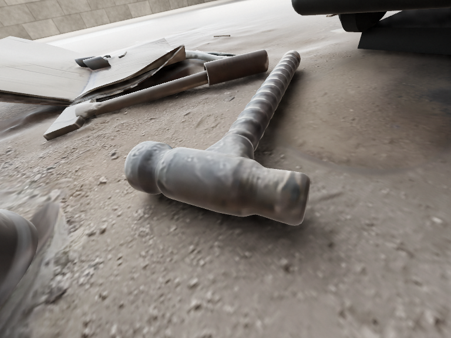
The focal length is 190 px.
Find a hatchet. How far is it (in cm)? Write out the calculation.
Pixel: (223, 71)
Edges: (51, 125), (268, 57)
Apparent size = √((268 - 51)² + (125 - 57)²) = 227 px
True size ≈ 32.3 cm
Depth = focal length × true size / apparent size = 190 × 32.3 / 227 = 27.0 cm
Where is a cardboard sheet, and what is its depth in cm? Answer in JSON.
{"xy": [36, 80], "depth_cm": 35.4}
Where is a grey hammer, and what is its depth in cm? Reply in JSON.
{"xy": [188, 170], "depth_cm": 10.5}
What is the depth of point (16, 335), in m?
0.086
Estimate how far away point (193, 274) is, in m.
0.095
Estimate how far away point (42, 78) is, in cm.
36.8
